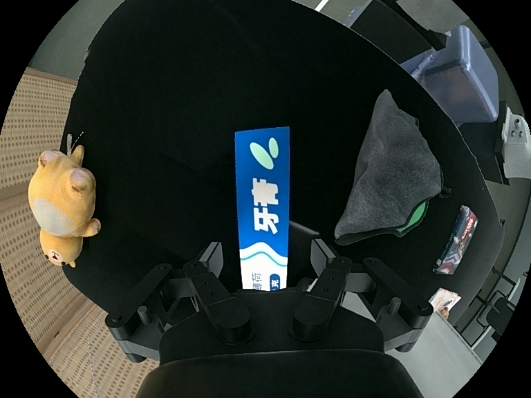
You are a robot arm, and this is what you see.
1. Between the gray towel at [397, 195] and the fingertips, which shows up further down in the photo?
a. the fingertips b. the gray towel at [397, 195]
a.
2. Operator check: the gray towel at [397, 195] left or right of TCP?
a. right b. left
a.
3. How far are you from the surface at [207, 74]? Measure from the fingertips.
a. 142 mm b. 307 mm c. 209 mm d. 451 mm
c.
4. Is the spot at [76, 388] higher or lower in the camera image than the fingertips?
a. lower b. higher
a.
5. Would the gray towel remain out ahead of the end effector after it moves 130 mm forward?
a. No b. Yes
a.
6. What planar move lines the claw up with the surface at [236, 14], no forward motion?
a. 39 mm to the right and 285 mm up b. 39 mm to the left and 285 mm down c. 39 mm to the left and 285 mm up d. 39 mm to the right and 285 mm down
c.
